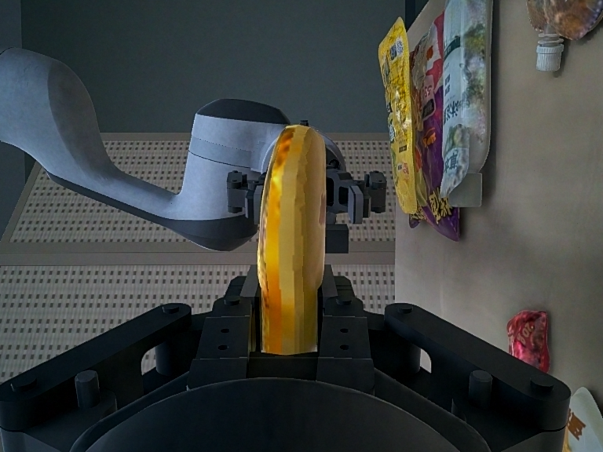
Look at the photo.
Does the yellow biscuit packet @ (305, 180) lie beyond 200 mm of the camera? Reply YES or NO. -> NO
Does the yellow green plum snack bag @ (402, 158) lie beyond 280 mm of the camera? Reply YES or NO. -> YES
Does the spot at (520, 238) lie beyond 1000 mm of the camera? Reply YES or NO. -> NO
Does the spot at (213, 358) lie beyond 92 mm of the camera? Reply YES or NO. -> YES
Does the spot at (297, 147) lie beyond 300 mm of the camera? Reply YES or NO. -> NO
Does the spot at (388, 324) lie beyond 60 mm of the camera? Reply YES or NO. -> YES
